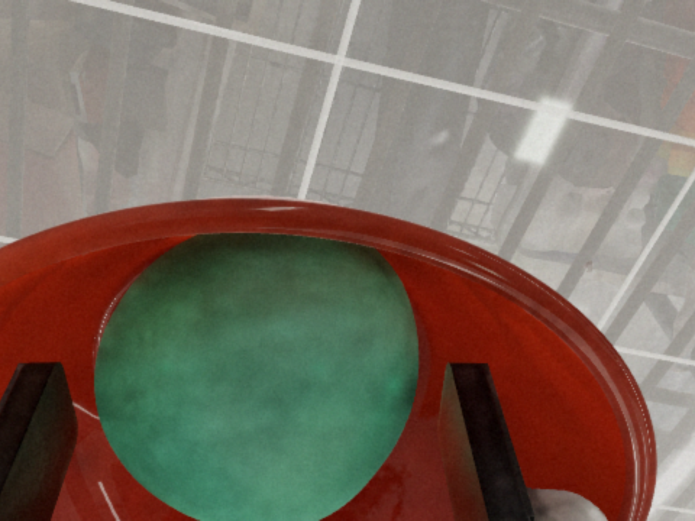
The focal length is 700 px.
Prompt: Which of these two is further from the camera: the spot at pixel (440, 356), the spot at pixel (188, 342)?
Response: the spot at pixel (440, 356)

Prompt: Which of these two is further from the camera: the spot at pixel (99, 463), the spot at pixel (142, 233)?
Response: the spot at pixel (99, 463)

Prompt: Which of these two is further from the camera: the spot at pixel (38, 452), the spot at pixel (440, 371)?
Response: the spot at pixel (440, 371)

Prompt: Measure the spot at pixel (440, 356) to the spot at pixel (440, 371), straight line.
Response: 5 mm

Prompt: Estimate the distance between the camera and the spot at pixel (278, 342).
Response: 113 mm

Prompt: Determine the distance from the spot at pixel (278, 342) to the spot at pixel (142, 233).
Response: 29 mm

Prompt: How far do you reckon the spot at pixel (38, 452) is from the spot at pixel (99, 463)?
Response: 75 mm

